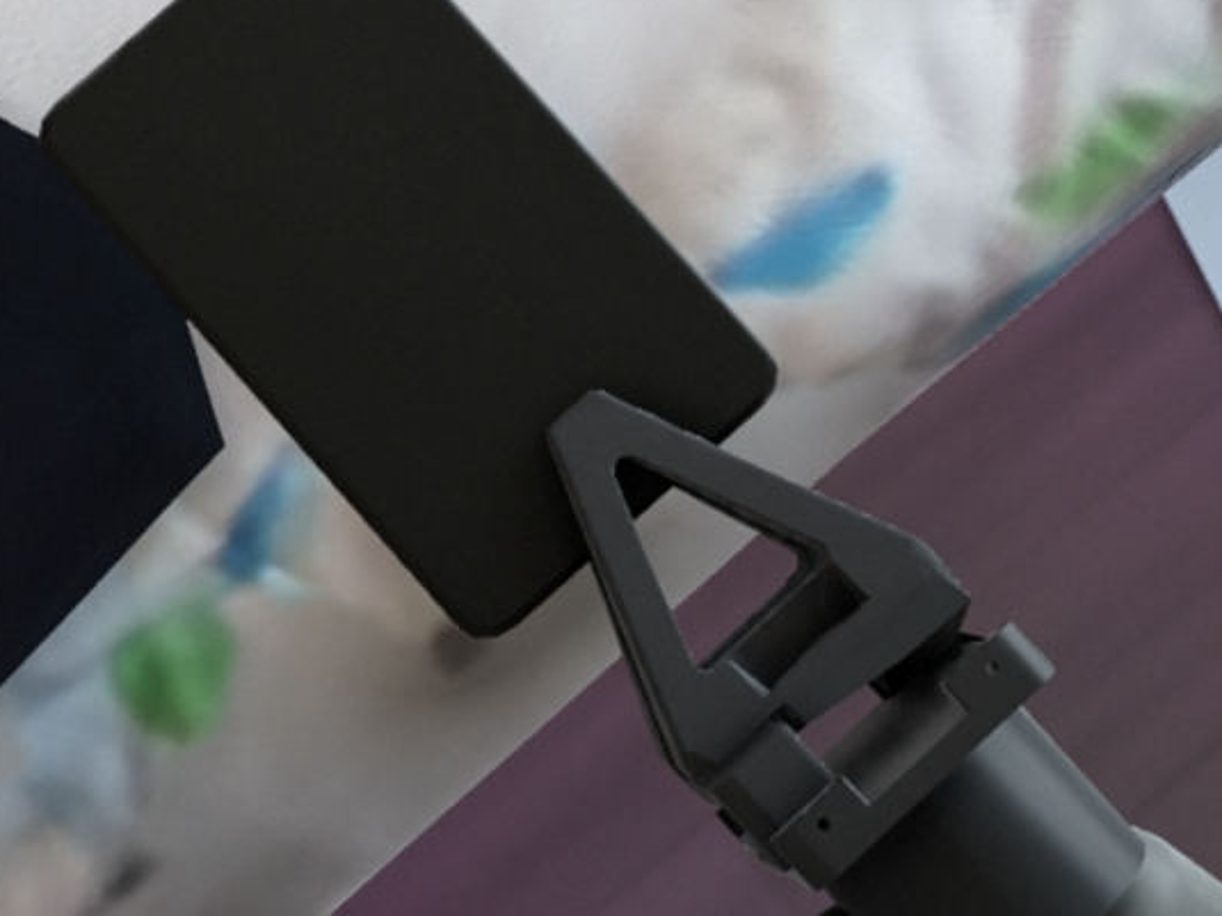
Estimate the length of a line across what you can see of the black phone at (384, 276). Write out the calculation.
True span ≈ 8.8 cm
Edges: (253, 392), (562, 121)
Span in the image = √((562 - 253)² + (392 - 121)²) = 411 px
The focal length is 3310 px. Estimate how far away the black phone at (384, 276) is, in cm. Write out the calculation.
Distance = focal length × true span / span in the image = 3310 × 8.8 / 411 = 70.9 cm
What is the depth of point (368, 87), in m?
0.713
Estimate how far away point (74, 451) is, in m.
0.766
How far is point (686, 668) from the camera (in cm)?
67.8
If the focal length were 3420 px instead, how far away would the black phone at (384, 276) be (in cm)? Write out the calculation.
Distance = focal length × true span / span in the image = 3420 × 8.8 / 411 = 73.2 cm
